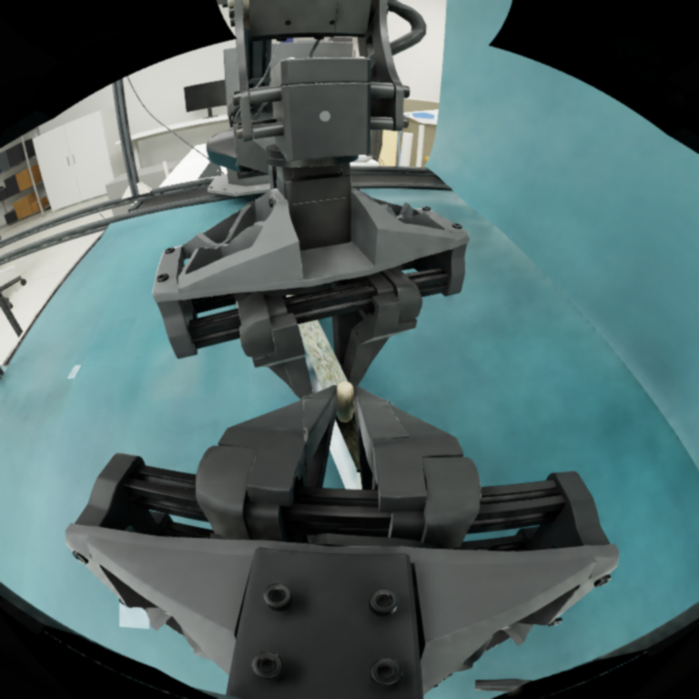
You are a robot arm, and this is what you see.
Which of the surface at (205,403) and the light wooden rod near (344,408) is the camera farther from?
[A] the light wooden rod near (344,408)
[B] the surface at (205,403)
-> B
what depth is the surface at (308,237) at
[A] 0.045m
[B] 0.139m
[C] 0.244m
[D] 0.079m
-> B
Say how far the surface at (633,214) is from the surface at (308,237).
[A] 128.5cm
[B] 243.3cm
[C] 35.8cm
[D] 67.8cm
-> C
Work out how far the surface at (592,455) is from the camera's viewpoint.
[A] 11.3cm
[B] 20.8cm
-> B
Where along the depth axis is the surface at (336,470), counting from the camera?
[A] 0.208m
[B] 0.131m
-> A
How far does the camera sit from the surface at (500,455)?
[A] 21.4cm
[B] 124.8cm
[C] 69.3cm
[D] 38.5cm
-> A
